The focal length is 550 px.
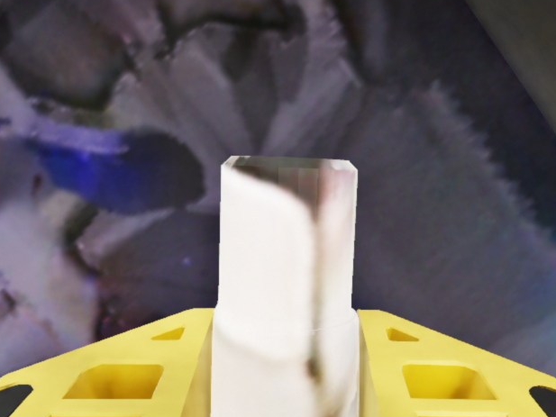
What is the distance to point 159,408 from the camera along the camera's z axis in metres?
0.064

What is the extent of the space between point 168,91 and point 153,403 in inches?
2.40

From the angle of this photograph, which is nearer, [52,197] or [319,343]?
[319,343]

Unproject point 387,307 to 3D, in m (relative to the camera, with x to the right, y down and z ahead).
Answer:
(0.022, 0.020, 0.106)

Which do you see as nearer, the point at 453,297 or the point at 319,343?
the point at 319,343

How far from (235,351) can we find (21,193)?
0.189 ft

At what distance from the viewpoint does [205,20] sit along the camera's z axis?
0.104m

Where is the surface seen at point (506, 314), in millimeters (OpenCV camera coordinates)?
(45, 21, 104)

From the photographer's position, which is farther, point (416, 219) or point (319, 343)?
point (416, 219)

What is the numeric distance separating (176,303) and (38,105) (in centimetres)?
4.6

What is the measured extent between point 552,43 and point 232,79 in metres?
0.055

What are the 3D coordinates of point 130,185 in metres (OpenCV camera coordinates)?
(-0.029, -0.004, 0.108)

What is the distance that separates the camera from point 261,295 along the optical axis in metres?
0.080

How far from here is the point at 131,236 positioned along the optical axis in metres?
0.109

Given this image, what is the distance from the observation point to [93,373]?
75 millimetres

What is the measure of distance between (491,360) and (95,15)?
0.091 m

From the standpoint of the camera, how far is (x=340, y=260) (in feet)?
0.272

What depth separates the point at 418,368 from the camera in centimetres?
7.5

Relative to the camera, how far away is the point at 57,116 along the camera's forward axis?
108mm

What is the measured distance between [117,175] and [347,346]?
5.6cm

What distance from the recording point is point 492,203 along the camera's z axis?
0.102 metres
